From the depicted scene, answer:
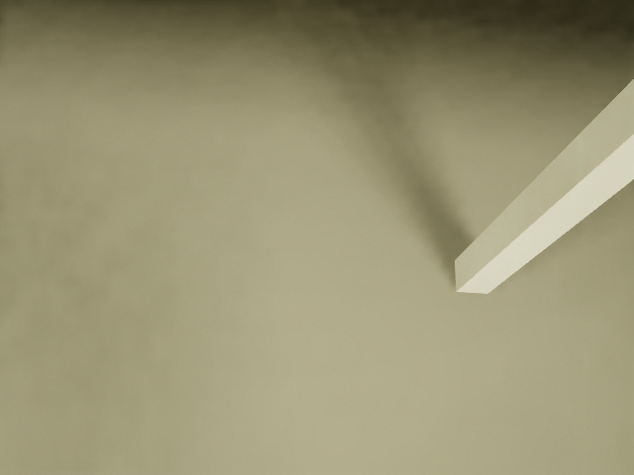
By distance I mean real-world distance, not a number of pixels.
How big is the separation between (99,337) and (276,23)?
0.468 meters

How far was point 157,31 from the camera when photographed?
0.977 metres

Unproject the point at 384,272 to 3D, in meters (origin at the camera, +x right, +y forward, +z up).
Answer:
(0.081, 0.908, -0.042)

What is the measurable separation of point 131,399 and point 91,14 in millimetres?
492

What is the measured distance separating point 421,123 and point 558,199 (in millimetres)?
360

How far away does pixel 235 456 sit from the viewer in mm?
811

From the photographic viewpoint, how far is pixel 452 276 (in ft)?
3.014

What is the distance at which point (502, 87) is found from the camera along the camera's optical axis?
1.024 meters

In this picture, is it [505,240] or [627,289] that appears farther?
[627,289]

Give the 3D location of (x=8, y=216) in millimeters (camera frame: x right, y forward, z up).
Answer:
(-350, 866, 24)

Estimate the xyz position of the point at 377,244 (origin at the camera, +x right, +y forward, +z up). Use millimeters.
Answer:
(73, 919, -9)

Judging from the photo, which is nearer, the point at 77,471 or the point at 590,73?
the point at 77,471

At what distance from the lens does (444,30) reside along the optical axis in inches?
41.07

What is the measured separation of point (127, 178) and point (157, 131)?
0.236 feet

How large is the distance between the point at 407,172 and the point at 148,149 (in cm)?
32.1

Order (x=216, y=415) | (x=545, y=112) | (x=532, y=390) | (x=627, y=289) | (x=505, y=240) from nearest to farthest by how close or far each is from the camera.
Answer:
(x=505, y=240) → (x=216, y=415) → (x=532, y=390) → (x=627, y=289) → (x=545, y=112)

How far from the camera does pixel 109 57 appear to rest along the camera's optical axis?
3.131 feet

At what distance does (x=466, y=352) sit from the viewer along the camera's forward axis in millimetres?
888

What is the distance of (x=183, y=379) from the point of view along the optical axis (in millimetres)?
831

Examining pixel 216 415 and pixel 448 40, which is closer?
pixel 216 415

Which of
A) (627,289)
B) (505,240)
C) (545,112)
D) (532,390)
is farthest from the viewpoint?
(545,112)

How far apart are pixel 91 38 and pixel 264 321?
42.4cm

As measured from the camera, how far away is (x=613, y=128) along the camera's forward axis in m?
0.567
